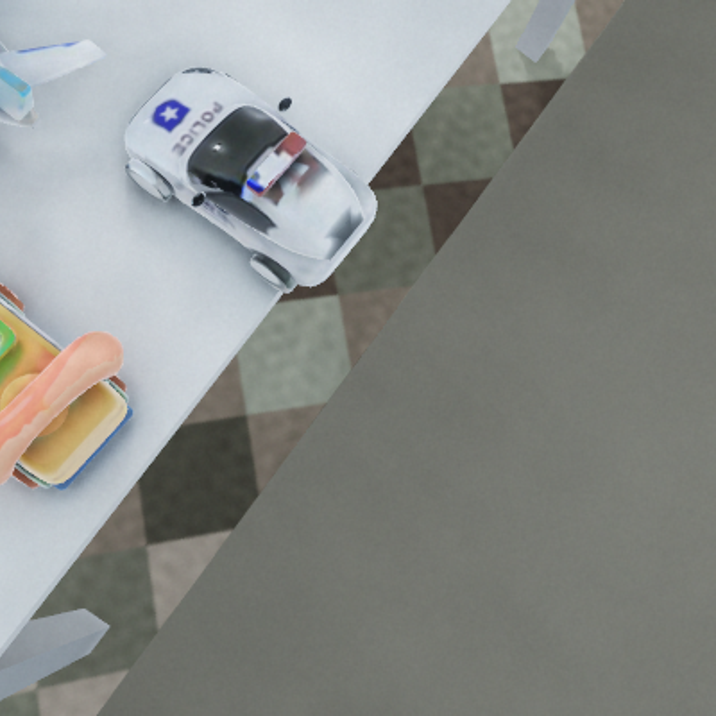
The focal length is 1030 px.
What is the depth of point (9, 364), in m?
0.48
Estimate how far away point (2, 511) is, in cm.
52.8
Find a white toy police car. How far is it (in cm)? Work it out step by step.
Position in the image: (233, 181)
Opposite edges: (150, 95), (354, 245)
Apparent size = √((354 - 150)² + (245 - 95)²) = 253 px
Real size ≈ 13.6 cm
Depth = focal length × real size / apparent size = 1030 × 13.6 / 253 = 55.4 cm
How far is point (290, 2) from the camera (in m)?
0.62
